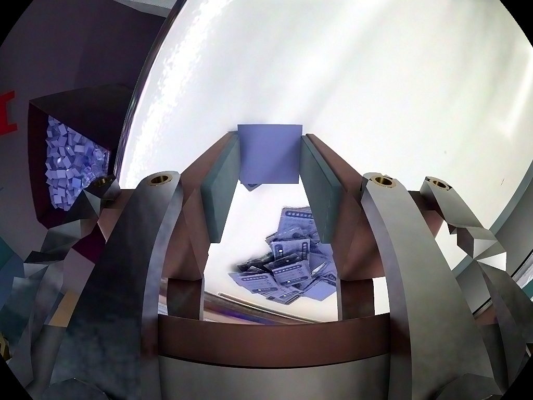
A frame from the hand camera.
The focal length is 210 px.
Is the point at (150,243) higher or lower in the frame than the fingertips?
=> lower
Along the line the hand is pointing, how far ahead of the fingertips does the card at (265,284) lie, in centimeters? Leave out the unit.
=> 1.9
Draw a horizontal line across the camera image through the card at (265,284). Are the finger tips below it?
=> no
